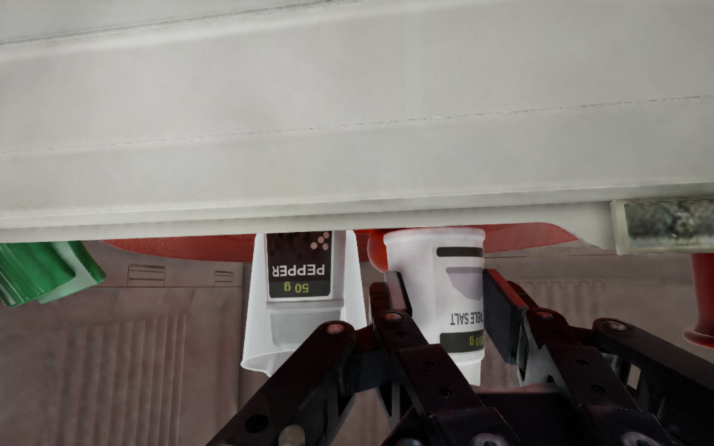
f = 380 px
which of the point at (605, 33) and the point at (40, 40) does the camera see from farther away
the point at (40, 40)

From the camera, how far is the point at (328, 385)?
~9.7 centimeters

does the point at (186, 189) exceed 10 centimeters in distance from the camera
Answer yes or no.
no

